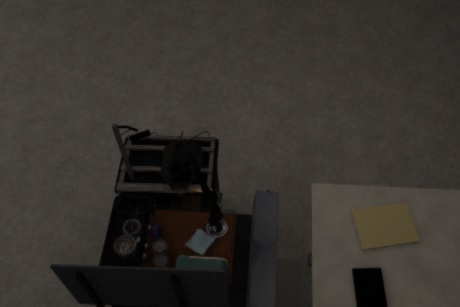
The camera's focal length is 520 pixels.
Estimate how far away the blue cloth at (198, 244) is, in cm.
236.4
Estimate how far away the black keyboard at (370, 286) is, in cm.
227.1
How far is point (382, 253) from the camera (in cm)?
237.5
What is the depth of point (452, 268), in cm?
234.6
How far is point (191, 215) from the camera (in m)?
2.48
